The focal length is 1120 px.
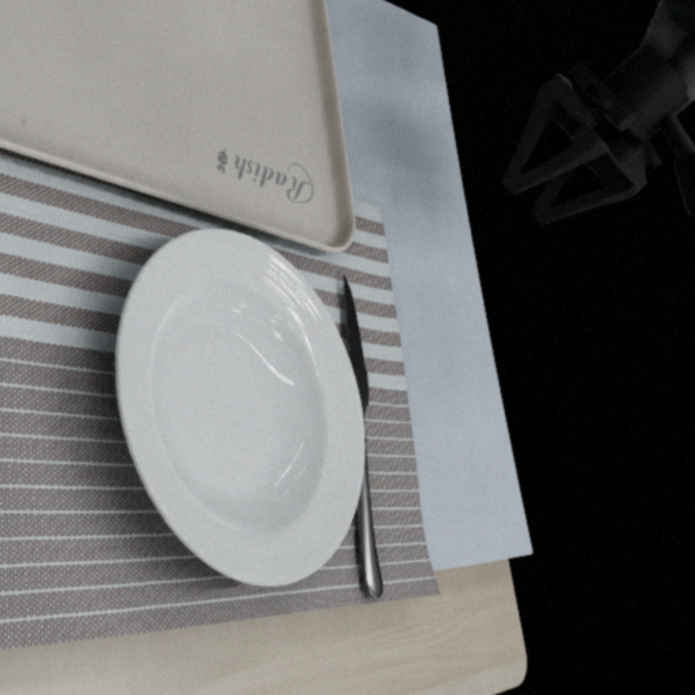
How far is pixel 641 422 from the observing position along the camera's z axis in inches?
75.41

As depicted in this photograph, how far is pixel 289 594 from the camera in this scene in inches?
27.12

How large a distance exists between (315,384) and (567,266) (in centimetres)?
144.7

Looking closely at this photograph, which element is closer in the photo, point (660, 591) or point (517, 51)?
point (660, 591)

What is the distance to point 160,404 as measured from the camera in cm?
62.5

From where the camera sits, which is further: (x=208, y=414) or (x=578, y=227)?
(x=578, y=227)

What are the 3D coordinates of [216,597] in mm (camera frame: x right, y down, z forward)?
(-74, 142, 638)

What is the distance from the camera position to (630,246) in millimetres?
2018

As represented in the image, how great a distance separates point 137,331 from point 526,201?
164.0 centimetres

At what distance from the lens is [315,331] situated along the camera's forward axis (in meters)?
0.720

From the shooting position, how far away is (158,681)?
0.620 metres

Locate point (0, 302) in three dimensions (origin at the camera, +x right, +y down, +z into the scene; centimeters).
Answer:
(-17.6, -2.3, 56.5)

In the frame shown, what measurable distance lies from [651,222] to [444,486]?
126.7cm

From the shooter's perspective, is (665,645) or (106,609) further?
(665,645)

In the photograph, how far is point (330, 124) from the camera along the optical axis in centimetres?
84.0

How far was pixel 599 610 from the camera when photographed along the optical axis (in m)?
1.920

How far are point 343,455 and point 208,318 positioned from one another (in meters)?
0.124

